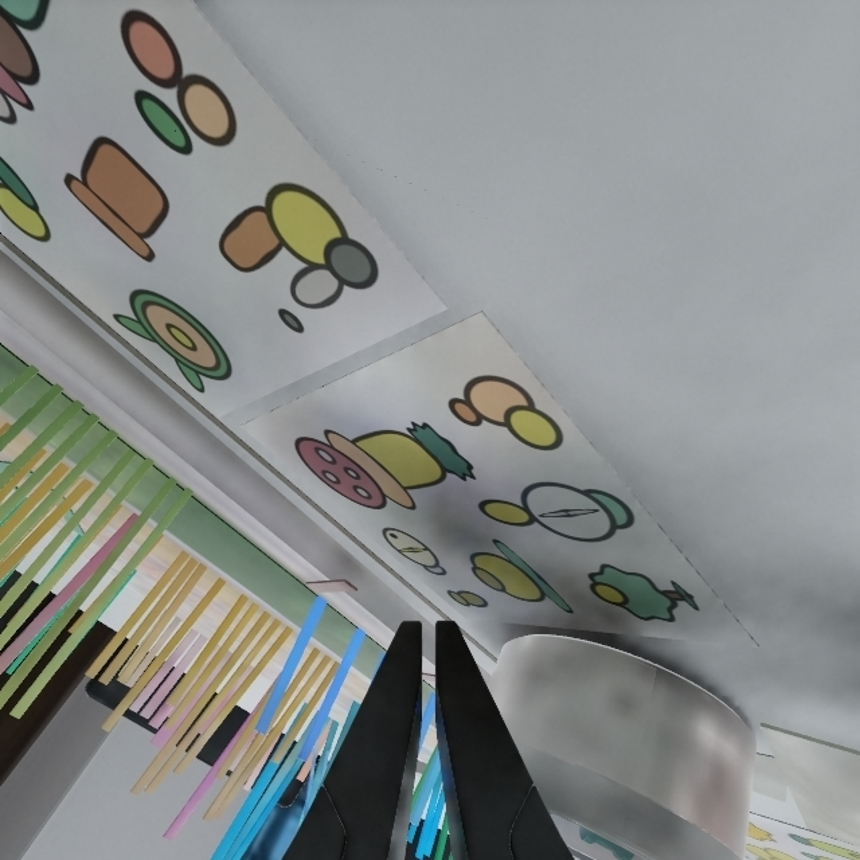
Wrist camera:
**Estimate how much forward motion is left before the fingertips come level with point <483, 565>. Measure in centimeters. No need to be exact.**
1 centimetre

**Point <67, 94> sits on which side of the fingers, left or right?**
left

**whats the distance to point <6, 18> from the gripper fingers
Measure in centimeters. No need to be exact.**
11 centimetres

